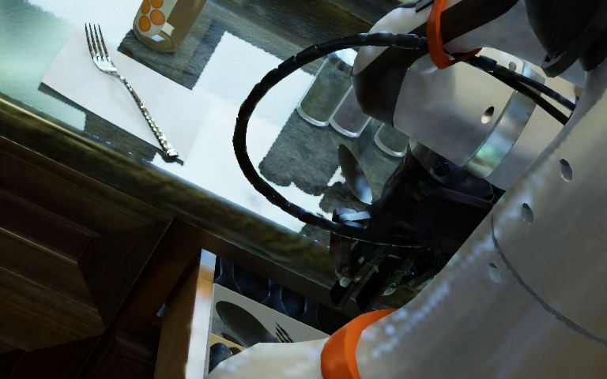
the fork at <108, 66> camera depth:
1.51 metres
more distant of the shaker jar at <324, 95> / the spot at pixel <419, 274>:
the shaker jar at <324, 95>
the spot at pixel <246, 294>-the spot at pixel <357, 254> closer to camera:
the spot at pixel <357, 254>
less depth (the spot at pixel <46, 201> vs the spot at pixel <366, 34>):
the spot at pixel <366, 34>
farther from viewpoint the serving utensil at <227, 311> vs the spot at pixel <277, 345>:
the serving utensil at <227, 311>
